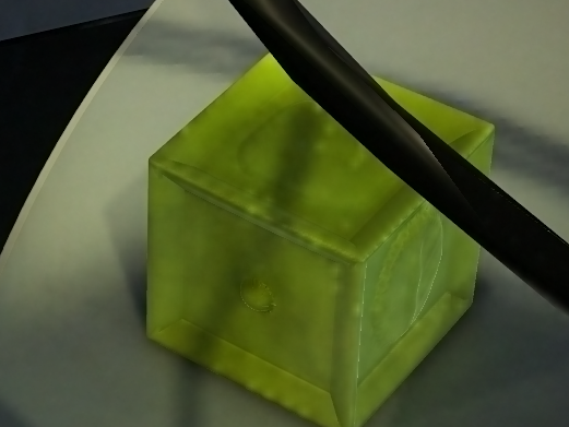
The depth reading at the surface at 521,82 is 62.6 centimeters.
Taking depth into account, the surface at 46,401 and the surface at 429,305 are 8.8 centimeters apart.
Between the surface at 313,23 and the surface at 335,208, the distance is 27.9 centimeters.
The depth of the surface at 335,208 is 51.2 centimeters.
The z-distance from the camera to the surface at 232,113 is 53.1 centimeters.
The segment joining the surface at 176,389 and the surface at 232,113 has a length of 6.2 centimeters.
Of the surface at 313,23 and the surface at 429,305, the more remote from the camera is the surface at 429,305.
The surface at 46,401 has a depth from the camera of 53.5 centimeters.
